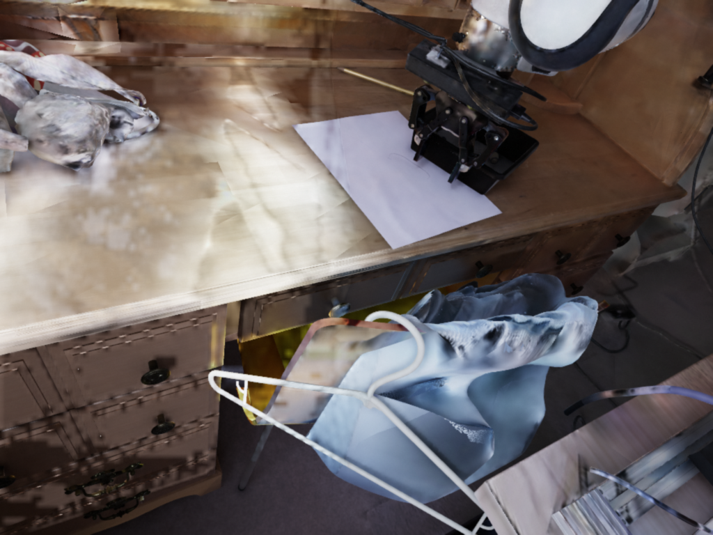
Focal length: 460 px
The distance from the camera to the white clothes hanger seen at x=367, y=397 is 19.2 in.
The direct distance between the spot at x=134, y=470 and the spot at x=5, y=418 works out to 11.6 in.
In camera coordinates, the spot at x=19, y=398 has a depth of 18.5 in.
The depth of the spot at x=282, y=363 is 32.2 in.
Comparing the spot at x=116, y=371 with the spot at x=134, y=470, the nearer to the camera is the spot at x=116, y=371.
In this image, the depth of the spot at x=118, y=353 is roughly 19.2 in.
